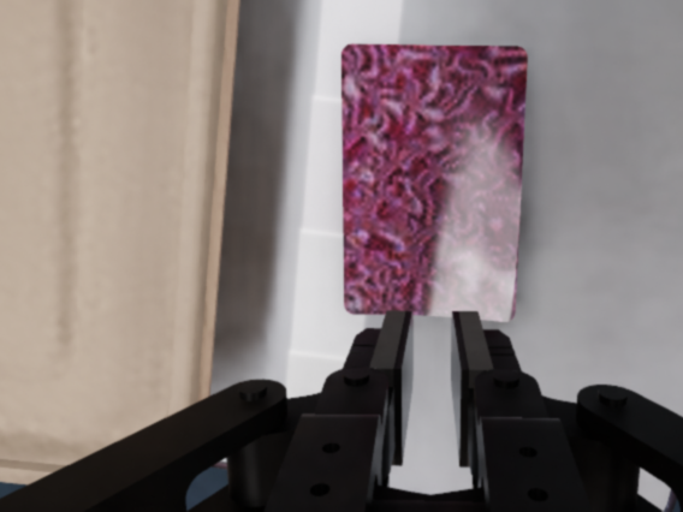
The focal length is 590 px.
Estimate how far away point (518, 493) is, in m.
0.073
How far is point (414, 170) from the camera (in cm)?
19.0
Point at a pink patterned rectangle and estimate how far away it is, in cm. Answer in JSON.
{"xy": [445, 213], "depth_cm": 19.2}
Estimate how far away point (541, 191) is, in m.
0.191
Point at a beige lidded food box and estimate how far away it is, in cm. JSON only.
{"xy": [217, 194], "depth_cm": 15.3}
